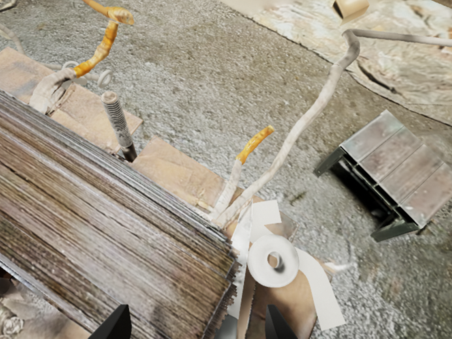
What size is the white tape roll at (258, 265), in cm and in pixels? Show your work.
Physical size ~ 3.9 cm
Edges: (255, 279), (291, 243)
Apparent size = sqrt((291 - 255)**2 + (279 - 243)**2) = 51 px
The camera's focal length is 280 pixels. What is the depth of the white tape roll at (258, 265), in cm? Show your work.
Depth = focal length * physical size / apparent size = 280 * 3.9 / 51 = 21.4 cm
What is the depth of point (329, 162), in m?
0.72
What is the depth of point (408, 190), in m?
0.61
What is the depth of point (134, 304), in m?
0.14
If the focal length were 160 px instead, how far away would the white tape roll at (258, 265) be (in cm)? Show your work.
Depth = focal length * physical size / apparent size = 160 * 3.9 / 51 = 12.2 cm
